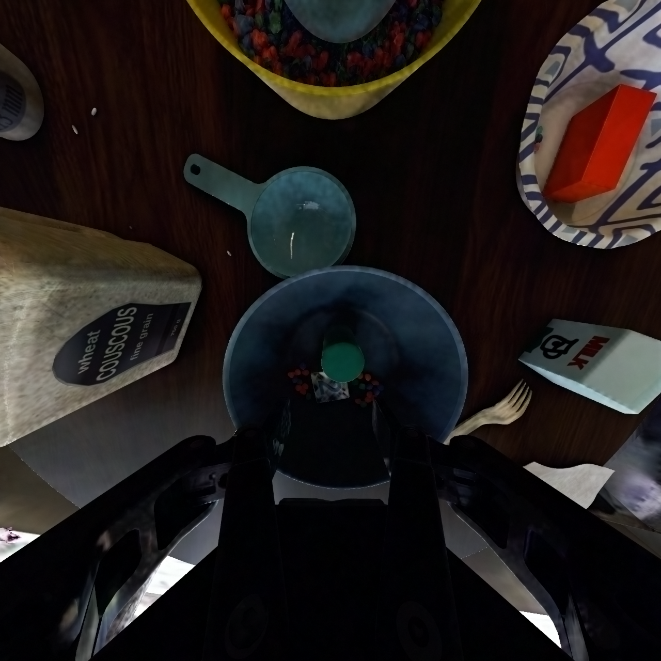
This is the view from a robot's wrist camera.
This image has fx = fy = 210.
How far is the red block at pixel (x=573, y=172) from where the picture was taken?
6.1in
I need the distance between the fingertips and the teal measuring cup at pixel (x=321, y=217).
5.9in
What lateral correction lines the TCP up with the small multicoloured pellets at pixel (x=302, y=60)?
left 0.7in
What planar nudge makes the fingers point straight at the red block at pixel (x=573, y=172)?
right 7.2in, up 6.5in
The point at (x=441, y=192), left of the hand or right of it?
right
From the tips of the fingers, how far is it to the point at (x=543, y=54)?
12.2in
